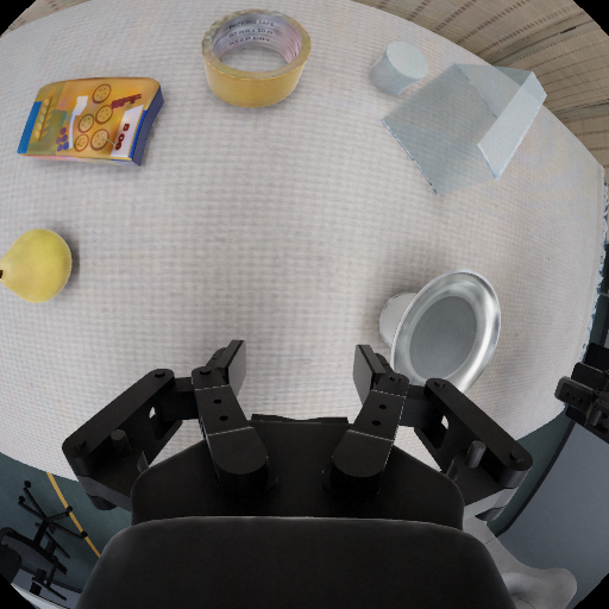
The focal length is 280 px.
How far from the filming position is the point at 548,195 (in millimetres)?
330

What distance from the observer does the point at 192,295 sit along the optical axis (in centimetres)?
25.8

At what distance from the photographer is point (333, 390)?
12.45 inches

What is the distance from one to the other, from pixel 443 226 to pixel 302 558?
344 millimetres

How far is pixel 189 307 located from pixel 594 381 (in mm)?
435

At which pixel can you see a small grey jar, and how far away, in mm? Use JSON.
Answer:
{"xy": [383, 77], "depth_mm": 219}

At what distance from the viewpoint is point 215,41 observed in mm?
162

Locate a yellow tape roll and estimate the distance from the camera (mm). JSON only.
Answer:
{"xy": [259, 93], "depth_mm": 196}

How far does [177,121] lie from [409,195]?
25.6cm

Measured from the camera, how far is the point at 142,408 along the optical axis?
0.257 ft

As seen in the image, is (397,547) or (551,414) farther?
(551,414)

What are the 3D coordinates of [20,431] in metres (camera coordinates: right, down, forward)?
(-0.436, 0.195, 0.237)

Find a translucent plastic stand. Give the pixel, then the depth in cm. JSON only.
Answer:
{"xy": [451, 125], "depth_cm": 19.7}

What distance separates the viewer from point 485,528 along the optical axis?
34.9 centimetres

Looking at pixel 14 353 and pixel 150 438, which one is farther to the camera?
pixel 14 353

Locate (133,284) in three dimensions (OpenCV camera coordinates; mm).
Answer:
(-169, -19, 242)

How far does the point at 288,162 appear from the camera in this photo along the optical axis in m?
0.246

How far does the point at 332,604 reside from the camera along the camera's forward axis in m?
0.014

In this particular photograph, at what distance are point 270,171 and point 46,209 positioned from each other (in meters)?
0.251

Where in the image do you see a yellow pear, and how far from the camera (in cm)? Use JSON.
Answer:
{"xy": [32, 268], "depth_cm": 15.7}

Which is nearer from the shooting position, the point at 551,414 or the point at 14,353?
the point at 14,353
